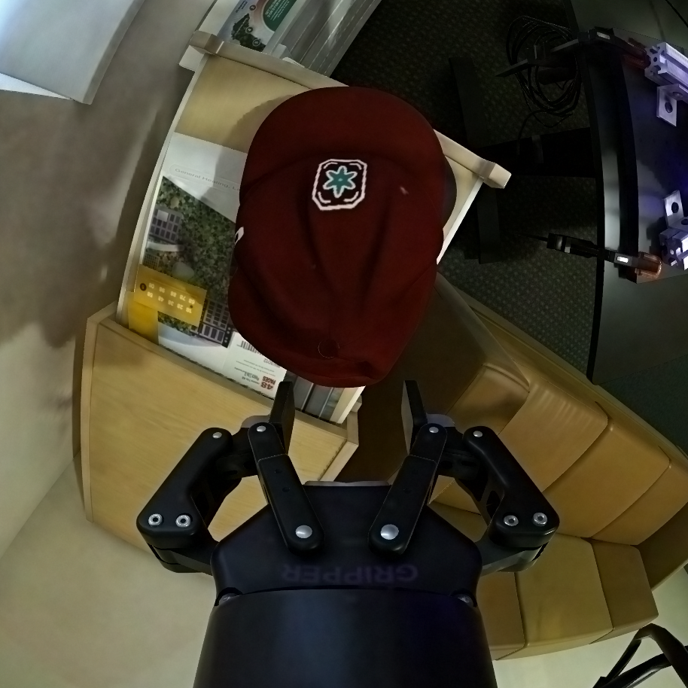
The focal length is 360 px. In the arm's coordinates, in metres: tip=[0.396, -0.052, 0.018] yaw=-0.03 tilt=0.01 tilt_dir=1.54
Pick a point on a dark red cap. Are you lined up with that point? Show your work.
Dark red cap: pixel (327, 210)
Spot straight below the gripper: (348, 356)
Offset right in the picture ~ -0.016 m
Offset up in the picture ~ 0.088 m
Picture right, in the arm's axes = (cos(yaw), sin(yaw)) = (cos(-0.03), sin(-0.03)) = (1.000, -0.030)
Picture up, in the arm's axes = (-sin(yaw), cos(yaw)) = (0.030, 1.000)
Move = offset right * picture right + offset up * picture up = -0.016 * (1.000, -0.030) + 0.088 * (0.030, 1.000) = (-0.013, 0.088) m
Goal = tip + move = (0.396, -0.052) + (-0.013, 0.088) = (0.383, 0.036) m
Distance to move = sqrt((-0.013)**2 + 0.088**2) = 0.089 m
Lined up (within 0.02 m)? 0.089 >= 0.02, so no
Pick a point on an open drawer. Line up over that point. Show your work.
Open drawer: pixel (257, 85)
Spot straight below the gripper: (348, 356)
Offset right in the picture ~ -0.100 m
Offset up in the picture ~ 0.222 m
Picture right, in the arm's axes = (cos(yaw), sin(yaw)) = (cos(-0.03), sin(-0.03)) = (1.000, -0.030)
Picture up, in the arm's axes = (-sin(yaw), cos(yaw)) = (0.030, 1.000)
Move = offset right * picture right + offset up * picture up = -0.100 * (1.000, -0.030) + 0.222 * (0.030, 1.000) = (-0.093, 0.225) m
Goal = tip + move = (0.396, -0.052) + (-0.093, 0.225) = (0.303, 0.173) m
Distance to move = sqrt((-0.093)**2 + 0.225**2) = 0.243 m
Lined up already (within 0.02 m)? 0.243 >= 0.02, so no
